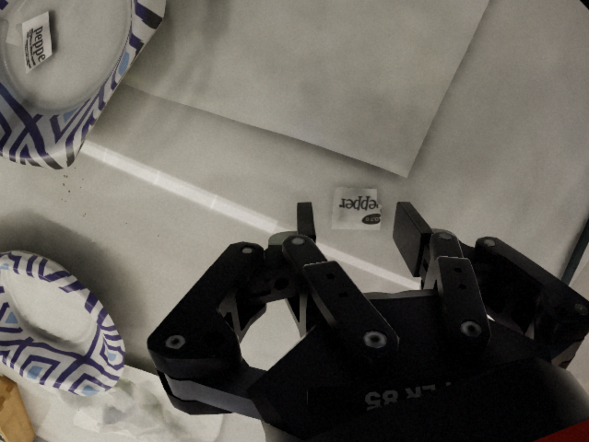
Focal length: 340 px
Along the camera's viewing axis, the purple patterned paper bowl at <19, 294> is 22.0 centimeters out.
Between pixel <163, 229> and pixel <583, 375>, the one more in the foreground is pixel <163, 229>.
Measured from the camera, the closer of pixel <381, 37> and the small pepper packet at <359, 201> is pixel <381, 37>.
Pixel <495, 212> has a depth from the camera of 18.8 centimeters.
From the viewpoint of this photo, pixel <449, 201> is 18.5 centimeters away.
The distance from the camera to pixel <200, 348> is 7.6 centimeters.
